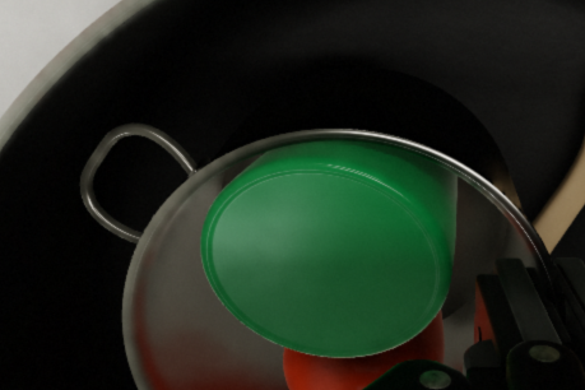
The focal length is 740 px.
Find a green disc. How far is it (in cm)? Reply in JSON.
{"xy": [319, 252], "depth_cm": 14.2}
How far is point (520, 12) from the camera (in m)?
0.223
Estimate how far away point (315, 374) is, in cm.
16.2
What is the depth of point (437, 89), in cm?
19.5
